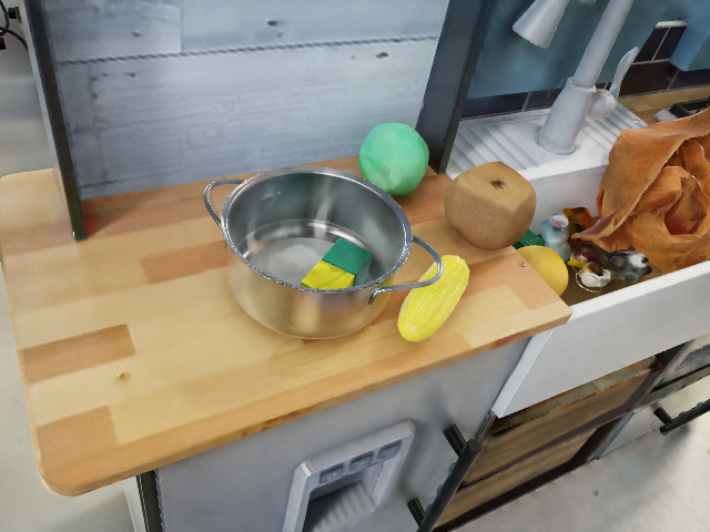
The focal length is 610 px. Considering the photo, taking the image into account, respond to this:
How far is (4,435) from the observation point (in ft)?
3.098

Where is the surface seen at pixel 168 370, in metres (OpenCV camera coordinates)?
(-0.123, 0.069, 0.401)

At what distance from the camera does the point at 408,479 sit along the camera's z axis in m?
0.650

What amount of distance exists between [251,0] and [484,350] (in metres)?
0.318

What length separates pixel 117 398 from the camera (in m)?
0.381

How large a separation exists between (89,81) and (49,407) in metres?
0.231

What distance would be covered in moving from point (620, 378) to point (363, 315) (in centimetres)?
59.0

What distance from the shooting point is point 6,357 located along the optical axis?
104.1 cm

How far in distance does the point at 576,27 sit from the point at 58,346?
1.842 ft

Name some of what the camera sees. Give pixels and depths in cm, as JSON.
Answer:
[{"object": "steel pot", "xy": [269, 210], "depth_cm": 49.1}, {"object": "grey faucet spout", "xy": [609, 22], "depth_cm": 59.3}, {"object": "green round toy", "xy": [398, 173], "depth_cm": 54.5}, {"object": "green block", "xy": [358, 266], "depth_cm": 45.4}, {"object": "brown plush kiwi", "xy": [485, 208], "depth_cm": 50.3}, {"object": "yellow corn", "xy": [430, 298], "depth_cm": 44.2}]

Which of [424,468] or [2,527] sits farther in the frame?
[2,527]

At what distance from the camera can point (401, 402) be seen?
50.3cm

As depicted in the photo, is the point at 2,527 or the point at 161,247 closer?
the point at 161,247

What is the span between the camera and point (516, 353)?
21.64 inches

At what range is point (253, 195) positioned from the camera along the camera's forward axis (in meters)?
0.466

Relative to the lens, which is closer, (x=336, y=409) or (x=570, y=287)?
(x=336, y=409)

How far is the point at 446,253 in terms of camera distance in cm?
53.1

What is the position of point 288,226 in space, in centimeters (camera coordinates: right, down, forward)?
(-5.5, -3.3, 51.2)
